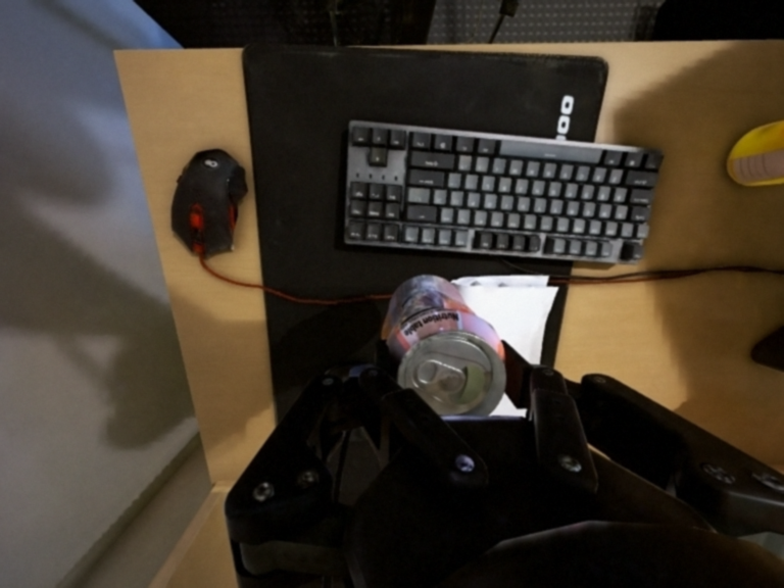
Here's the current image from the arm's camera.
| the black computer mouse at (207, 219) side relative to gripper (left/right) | left |
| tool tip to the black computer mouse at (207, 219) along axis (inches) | 6.5 |
